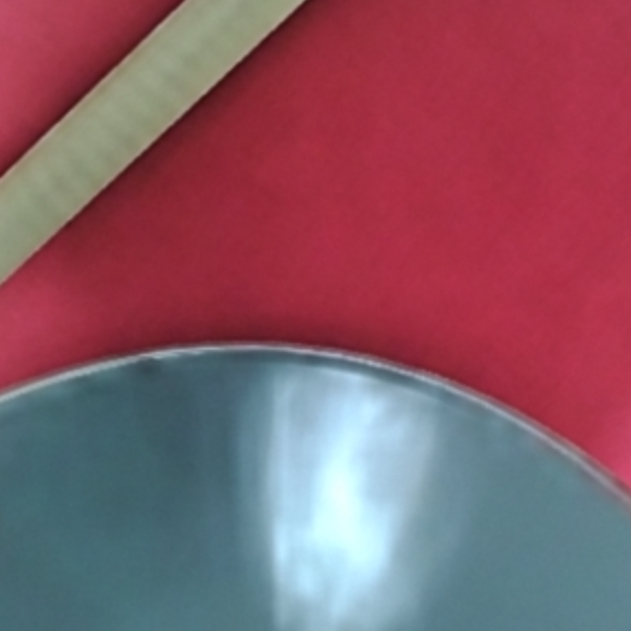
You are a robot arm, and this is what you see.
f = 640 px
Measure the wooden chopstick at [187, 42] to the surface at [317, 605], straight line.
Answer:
It comes to 3 in.
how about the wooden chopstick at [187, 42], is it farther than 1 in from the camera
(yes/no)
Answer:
Yes
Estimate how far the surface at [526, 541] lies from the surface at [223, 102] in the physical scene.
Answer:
Straight line: 2 in.
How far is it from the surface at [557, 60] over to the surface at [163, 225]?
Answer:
Straight line: 2 in.
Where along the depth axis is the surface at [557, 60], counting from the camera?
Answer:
About 3 in.
